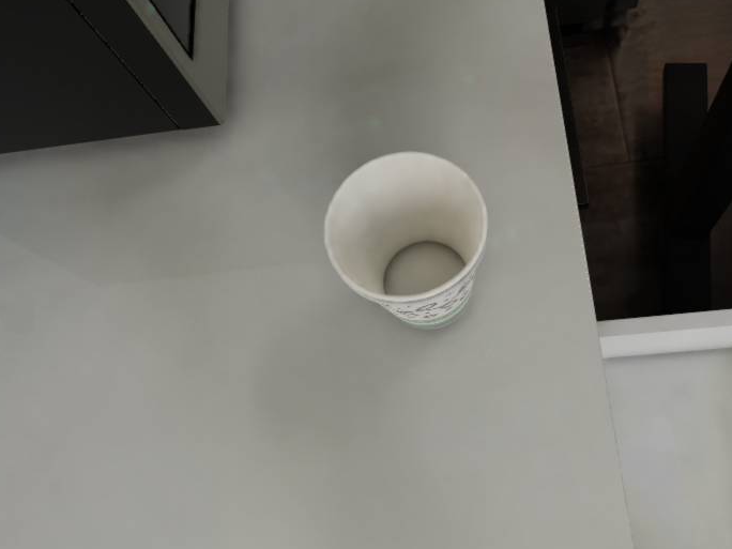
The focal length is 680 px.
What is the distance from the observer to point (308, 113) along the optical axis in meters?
0.550

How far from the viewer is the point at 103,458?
0.493m

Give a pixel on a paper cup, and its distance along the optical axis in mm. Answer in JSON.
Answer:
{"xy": [426, 204], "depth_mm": 429}

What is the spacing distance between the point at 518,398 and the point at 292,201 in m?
0.224

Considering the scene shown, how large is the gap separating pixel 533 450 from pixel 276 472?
0.172 metres

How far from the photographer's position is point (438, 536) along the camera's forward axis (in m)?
0.433

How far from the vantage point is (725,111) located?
868 mm

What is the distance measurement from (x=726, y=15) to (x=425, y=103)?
1252 millimetres

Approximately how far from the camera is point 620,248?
1.338 metres

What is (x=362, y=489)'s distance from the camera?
0.451 meters

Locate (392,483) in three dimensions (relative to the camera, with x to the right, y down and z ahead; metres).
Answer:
(0.017, 0.137, 0.448)

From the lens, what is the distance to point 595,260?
4.399 ft

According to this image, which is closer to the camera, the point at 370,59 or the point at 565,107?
the point at 370,59

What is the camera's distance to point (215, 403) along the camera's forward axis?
1.605 ft

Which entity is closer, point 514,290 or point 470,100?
point 514,290

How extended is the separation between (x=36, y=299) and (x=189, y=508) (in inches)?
8.36

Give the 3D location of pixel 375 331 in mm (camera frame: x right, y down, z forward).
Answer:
(7, 40, 483)
